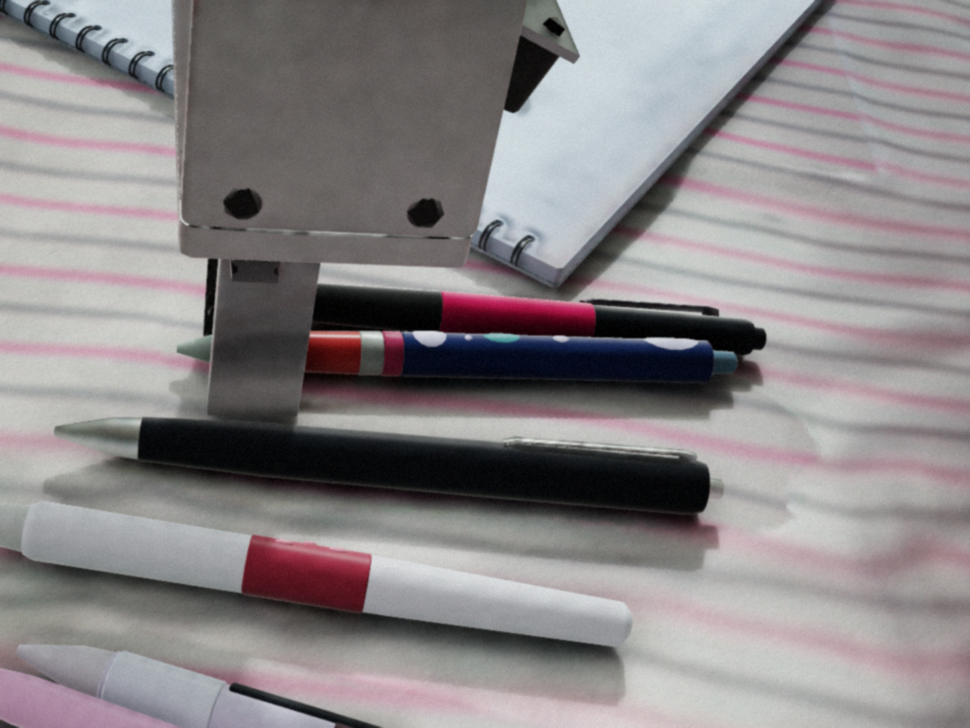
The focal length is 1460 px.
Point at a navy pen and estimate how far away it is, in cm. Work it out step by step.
Location: (461, 356)
Edge pixels: (520, 379), (521, 335)
Span in the image = sqrt((521 - 520)^2 + (379 - 335)^2) = 44 px
Actual span ≈ 1.0 cm
Depth = focal length * actual span / span in the image = 1460 * 1.0 / 44 = 33.2 cm
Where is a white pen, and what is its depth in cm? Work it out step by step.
Location: (360, 587)
Edge pixels: (309, 605), (319, 545)
Span in the image = sqrt((319 - 309)^2 + (605 - 545)^2) = 61 px
Actual span ≈ 1.2 cm
Depth = focal length * actual span / span in the image = 1460 * 1.2 / 61 = 28.7 cm
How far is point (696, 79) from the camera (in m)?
0.475
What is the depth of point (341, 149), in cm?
20.6
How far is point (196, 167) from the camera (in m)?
0.204
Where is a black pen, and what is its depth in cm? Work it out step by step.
Location: (369, 457)
Edge pixels: (55, 427), (724, 485)
Span in the image = sqrt((724 - 55)^2 + (485 - 427)^2) = 672 px
Actual span ≈ 14.4 cm
Depth = focal length * actual span / span in the image = 1460 * 14.4 / 672 = 31.3 cm
